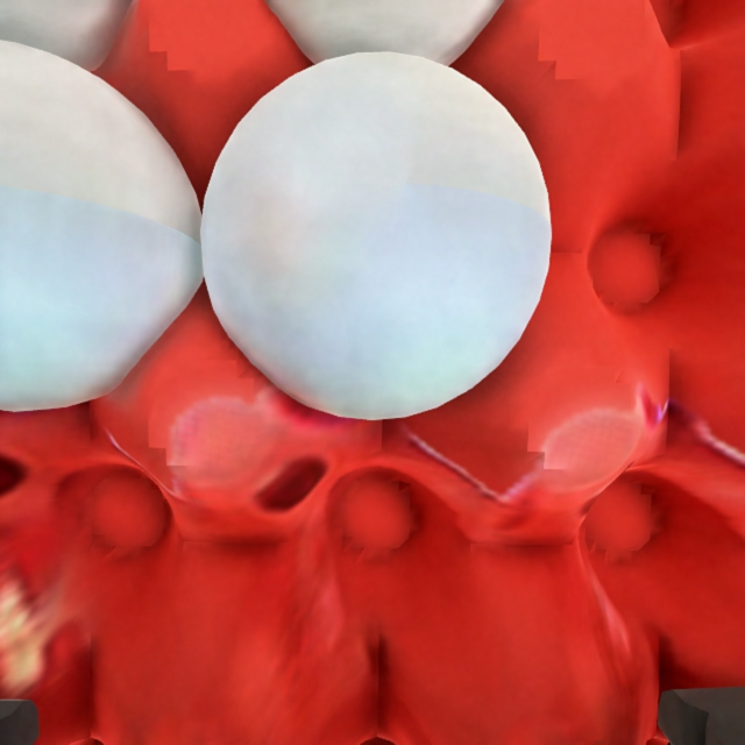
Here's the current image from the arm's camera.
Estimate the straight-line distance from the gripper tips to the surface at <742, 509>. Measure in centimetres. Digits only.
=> 7.0
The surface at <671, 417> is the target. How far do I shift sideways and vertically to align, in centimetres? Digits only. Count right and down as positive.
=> 5.1, -3.8
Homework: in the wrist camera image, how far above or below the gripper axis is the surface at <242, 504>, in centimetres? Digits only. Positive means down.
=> -2.8
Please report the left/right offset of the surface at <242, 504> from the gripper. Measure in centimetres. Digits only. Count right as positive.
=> -1.5
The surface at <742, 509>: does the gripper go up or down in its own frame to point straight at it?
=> up
